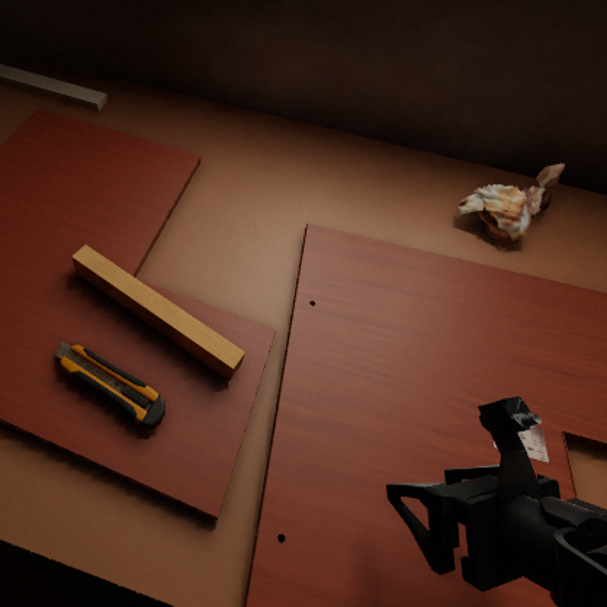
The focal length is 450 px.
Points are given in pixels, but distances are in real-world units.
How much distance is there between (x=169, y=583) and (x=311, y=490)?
0.565ft

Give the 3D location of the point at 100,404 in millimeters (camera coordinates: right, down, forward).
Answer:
(-251, 113, 498)

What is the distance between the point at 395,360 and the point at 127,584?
401 mm

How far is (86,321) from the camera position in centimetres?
53.9

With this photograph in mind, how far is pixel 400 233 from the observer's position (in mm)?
789

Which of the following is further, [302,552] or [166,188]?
[166,188]

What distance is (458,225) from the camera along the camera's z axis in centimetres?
83.0

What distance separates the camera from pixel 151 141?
73.1 cm

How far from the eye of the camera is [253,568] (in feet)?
1.564

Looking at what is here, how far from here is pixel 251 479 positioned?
53.2 cm

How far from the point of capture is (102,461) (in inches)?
18.58

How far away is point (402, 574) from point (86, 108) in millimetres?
858

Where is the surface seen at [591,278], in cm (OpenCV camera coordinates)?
(40.3, -5.9, 83.9)

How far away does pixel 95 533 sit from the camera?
45.5cm

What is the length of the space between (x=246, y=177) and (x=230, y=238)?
14.3 centimetres

